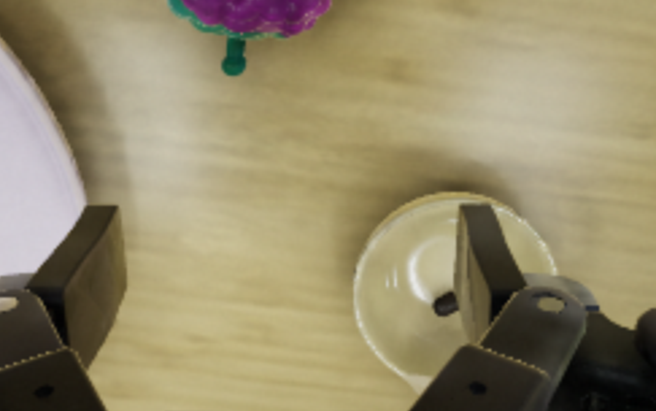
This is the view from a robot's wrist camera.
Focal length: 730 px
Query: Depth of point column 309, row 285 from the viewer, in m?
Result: 0.263 m
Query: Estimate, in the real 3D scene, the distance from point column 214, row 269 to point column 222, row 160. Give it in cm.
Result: 4.1 cm
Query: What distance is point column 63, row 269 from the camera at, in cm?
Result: 13.4 cm
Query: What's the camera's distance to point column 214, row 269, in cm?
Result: 26.0 cm
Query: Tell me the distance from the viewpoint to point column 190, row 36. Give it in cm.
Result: 22.5 cm
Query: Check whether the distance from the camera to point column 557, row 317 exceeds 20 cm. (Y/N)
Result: N
